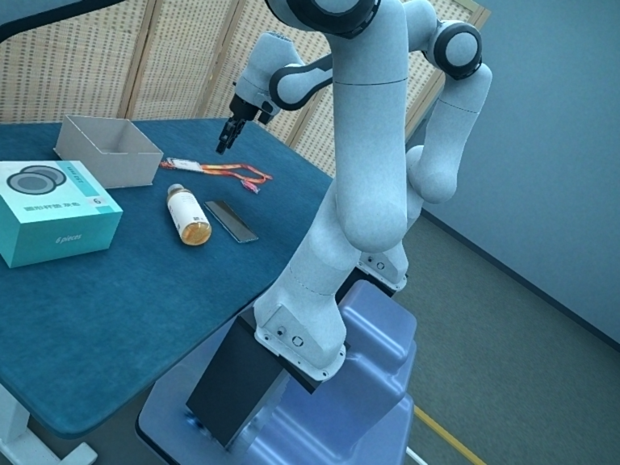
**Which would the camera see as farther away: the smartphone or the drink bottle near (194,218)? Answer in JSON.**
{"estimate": "smartphone"}

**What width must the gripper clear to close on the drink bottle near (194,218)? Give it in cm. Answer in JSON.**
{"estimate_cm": 6.7}

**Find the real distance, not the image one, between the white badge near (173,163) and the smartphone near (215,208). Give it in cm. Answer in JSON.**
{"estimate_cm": 22.1}

